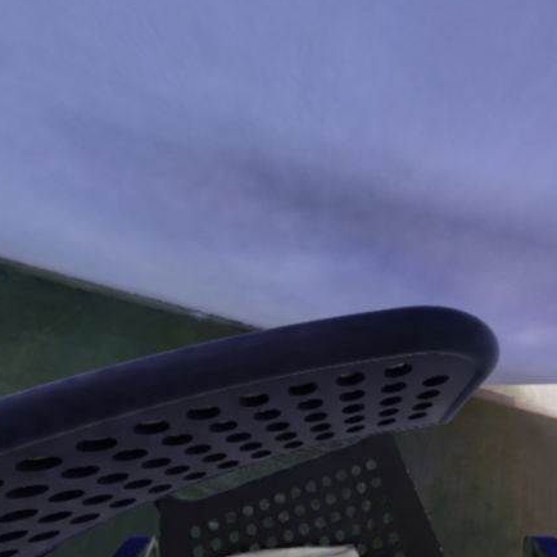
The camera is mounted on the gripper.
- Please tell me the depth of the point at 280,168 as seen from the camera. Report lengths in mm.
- Approximately 170 mm.
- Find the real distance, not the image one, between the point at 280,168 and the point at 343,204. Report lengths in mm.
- Approximately 42 mm.
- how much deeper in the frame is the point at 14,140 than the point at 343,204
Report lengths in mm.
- Approximately 93 mm.
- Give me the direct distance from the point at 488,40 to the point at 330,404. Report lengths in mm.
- Approximately 166 mm.
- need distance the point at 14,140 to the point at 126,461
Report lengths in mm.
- Approximately 242 mm.
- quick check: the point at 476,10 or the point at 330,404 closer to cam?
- The point at 476,10.
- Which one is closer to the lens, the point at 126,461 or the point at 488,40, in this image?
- The point at 488,40.
